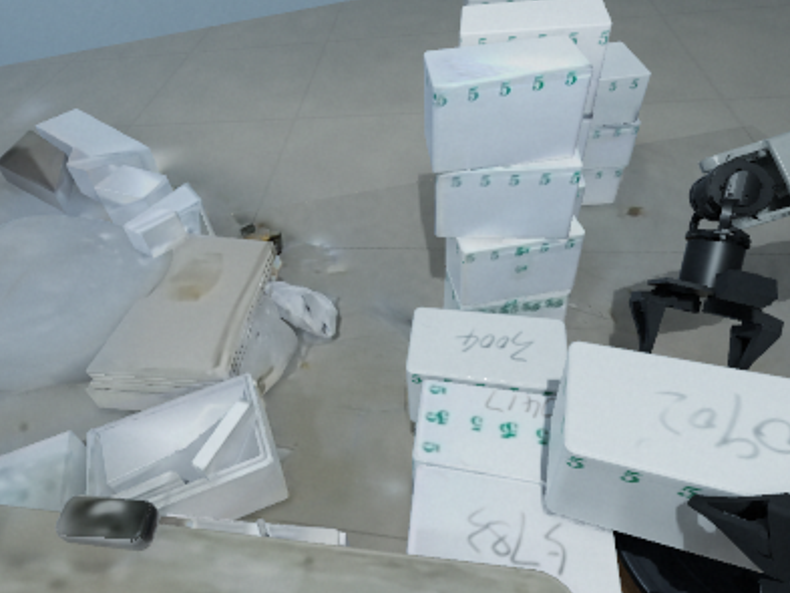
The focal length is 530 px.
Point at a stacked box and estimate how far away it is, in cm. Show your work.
Location: (507, 87)
Endpoints: (501, 42), (516, 164)
Span in pixels = √((516 − 501)² + (164 − 42)²) = 123 px
Actual span ≈ 21.4 cm
Depth = focal length × actual span / span in pixels = 530 × 21.4 / 123 = 92.2 cm
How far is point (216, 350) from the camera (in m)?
1.21
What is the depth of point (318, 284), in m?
1.54
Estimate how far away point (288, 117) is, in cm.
229.6
